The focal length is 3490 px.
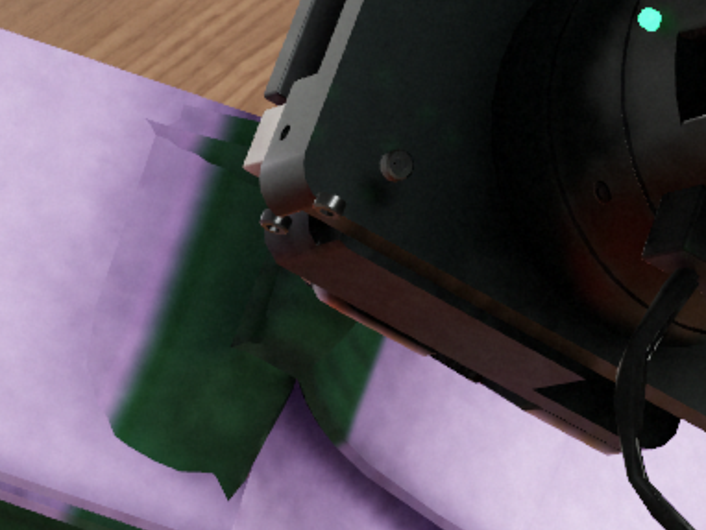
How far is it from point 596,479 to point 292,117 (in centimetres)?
18.4

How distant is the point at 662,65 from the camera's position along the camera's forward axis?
0.444 m

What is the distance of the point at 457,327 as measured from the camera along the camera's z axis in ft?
1.603

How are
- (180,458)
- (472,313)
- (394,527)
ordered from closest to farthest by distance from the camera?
(472,313), (180,458), (394,527)

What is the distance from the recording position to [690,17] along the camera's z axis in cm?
44.1

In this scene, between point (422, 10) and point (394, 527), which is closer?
point (422, 10)

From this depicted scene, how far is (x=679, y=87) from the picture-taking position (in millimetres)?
441

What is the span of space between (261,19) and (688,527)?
0.650 meters

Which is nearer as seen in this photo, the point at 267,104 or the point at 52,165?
the point at 52,165

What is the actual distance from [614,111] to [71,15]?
0.636m

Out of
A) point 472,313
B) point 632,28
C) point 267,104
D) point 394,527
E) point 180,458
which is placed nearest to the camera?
point 632,28

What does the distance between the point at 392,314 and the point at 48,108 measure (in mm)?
126

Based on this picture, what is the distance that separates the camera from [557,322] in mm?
482

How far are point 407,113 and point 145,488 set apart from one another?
0.130 meters

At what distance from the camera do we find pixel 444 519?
615mm

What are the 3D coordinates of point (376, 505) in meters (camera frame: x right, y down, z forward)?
(0.004, 0.043, 0.624)

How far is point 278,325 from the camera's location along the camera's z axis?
1.860 ft

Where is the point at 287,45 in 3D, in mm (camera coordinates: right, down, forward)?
(-9, -31, 494)

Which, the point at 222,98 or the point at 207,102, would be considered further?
the point at 222,98

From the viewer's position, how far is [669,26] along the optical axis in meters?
0.444

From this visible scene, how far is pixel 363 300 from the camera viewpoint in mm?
492

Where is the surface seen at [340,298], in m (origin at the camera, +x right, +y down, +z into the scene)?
(-0.002, 0.005, 0.494)

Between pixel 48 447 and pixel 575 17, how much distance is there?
154mm
